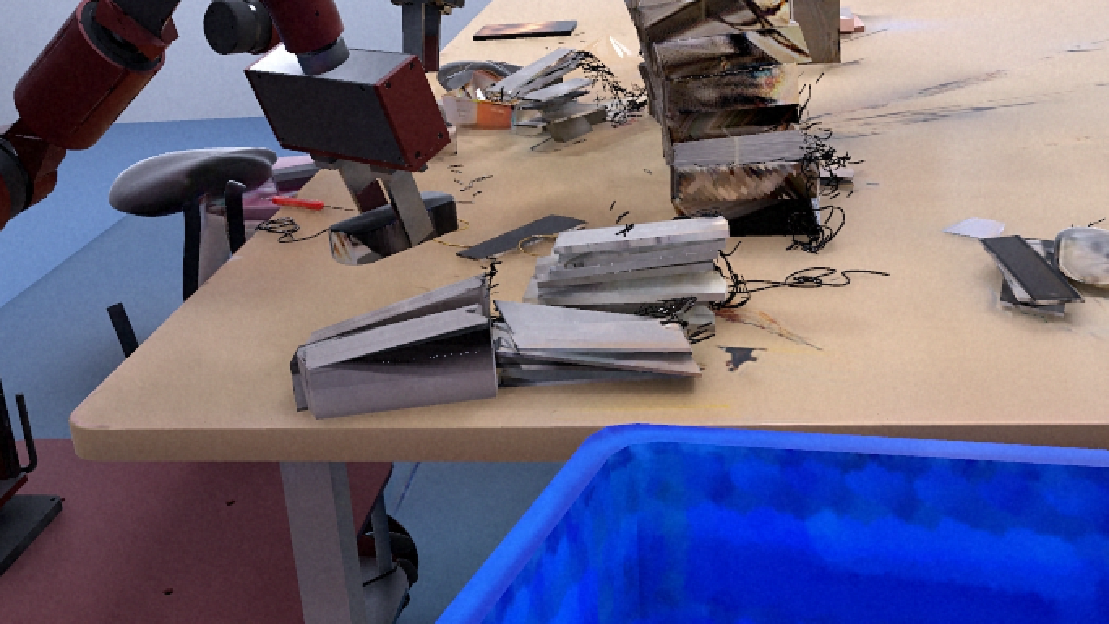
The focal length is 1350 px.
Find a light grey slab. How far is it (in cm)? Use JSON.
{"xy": [655, 229], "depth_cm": 102.6}
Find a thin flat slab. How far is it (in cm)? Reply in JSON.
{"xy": [683, 368], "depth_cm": 90.4}
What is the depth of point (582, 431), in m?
0.874
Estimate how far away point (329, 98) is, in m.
0.980
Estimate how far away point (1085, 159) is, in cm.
132.6
